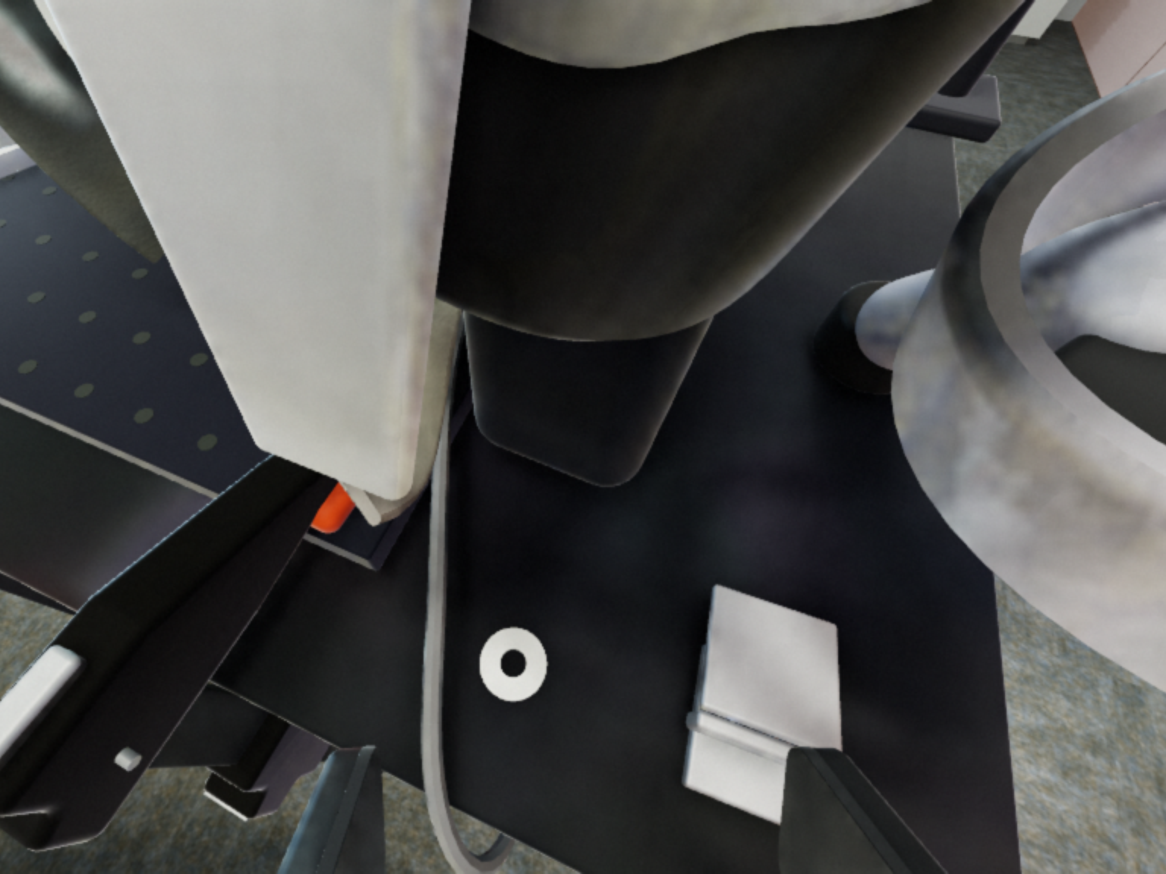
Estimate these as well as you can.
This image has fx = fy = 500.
Let's figure out how wide the washer at column 524, row 641 is. Use centimeters. Tell me briefly. -> Measured across, the washer at column 524, row 641 comes to 1.8 cm.
How far away from the viewer does the grey cord at column 430, row 697 sit in centimeters? Tell me briefly. -> The distance from the camera to the grey cord at column 430, row 697 is 12.1 cm.
Quick one: depth of the washer at column 524, row 641 in centimeters? Tell me briefly. -> Measured from the camera, the washer at column 524, row 641 is 13.6 cm away.
